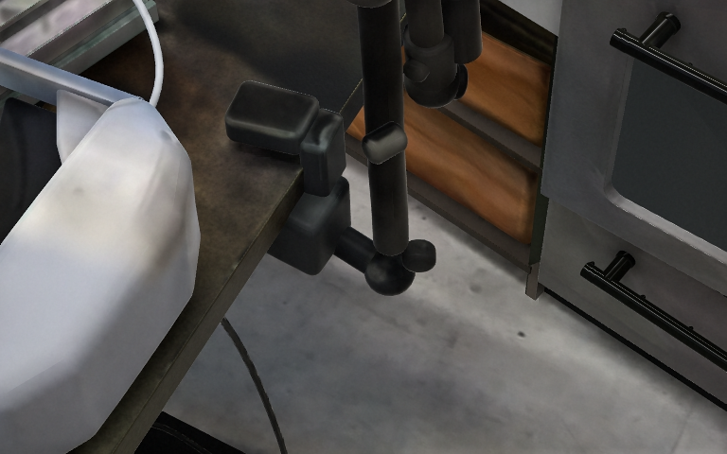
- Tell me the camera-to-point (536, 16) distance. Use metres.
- Roughly 1.32 m
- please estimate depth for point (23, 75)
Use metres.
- Roughly 0.85 m
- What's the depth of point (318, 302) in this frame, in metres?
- Roughly 1.68 m
